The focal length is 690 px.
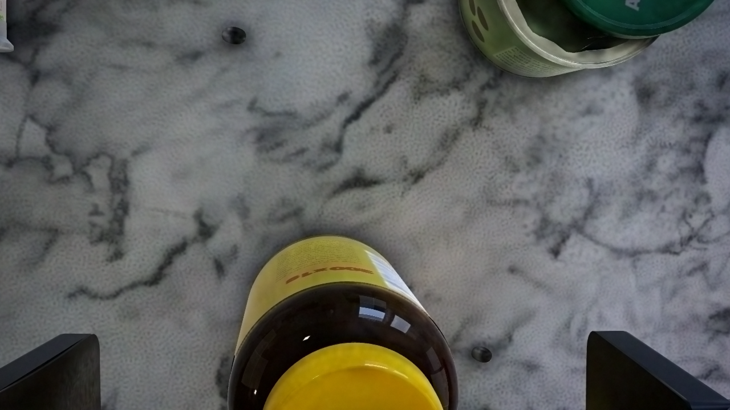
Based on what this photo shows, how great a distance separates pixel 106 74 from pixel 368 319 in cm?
19.4

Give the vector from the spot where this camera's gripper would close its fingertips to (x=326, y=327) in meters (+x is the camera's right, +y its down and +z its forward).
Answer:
(-0.009, 0.007, 0.085)

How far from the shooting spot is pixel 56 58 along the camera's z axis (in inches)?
12.86

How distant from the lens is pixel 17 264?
335 millimetres

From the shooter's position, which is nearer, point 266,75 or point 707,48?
point 266,75

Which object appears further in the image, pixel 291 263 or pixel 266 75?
pixel 266 75

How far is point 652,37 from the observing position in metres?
0.293

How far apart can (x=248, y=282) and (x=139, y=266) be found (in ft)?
0.179

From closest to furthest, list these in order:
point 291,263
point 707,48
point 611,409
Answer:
point 611,409 < point 291,263 < point 707,48

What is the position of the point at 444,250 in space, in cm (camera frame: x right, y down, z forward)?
(4.2, 2.4, 35.8)

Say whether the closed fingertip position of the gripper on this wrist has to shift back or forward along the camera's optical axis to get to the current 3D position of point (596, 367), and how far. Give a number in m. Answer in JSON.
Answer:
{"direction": "back", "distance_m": 0.018}

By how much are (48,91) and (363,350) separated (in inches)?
8.68

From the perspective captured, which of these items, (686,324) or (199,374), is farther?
(686,324)

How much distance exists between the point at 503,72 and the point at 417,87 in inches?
1.77

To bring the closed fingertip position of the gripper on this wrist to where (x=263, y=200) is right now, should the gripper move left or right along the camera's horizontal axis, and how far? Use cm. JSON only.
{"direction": "left", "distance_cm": 4.8}

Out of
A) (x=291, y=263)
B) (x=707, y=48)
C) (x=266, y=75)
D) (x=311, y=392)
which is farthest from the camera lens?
(x=707, y=48)

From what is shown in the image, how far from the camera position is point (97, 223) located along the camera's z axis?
33.7 cm

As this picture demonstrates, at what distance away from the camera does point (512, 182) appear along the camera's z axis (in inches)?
14.08

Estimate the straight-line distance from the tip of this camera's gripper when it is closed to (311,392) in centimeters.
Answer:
6.4

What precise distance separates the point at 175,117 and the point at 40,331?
4.96 inches

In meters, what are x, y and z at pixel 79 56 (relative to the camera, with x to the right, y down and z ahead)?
(-0.136, -0.071, 0.328)

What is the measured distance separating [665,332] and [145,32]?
0.315m

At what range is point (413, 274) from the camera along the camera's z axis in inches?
14.06

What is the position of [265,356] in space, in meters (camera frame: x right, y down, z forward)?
(-0.032, 0.048, 0.219)

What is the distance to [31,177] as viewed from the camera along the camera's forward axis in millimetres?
331

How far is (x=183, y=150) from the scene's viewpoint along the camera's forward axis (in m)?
0.338

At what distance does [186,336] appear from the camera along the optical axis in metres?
0.348
